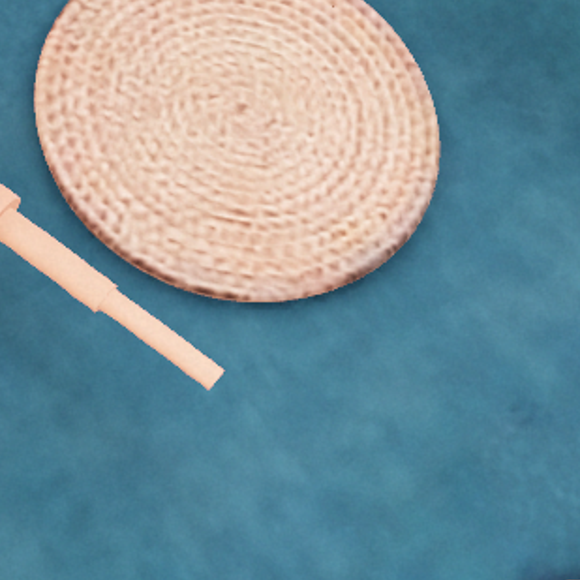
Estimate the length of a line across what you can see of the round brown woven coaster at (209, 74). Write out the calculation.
Real span ≈ 16.2 cm
Edge pixels: (38, 123), (436, 123)
Span in the image = 436 − 38 = 398 px
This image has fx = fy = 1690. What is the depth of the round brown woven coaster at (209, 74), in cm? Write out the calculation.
Distance from the camera = focal length × real span / span in the image = 1690 × 16.2 / 398 = 68.8 cm
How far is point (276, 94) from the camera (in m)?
0.676
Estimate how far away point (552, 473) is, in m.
0.625
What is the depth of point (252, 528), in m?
0.601
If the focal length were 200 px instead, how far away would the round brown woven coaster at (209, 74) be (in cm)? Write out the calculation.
Distance from the camera = focal length × real span / span in the image = 200 × 16.2 / 398 = 8.1 cm
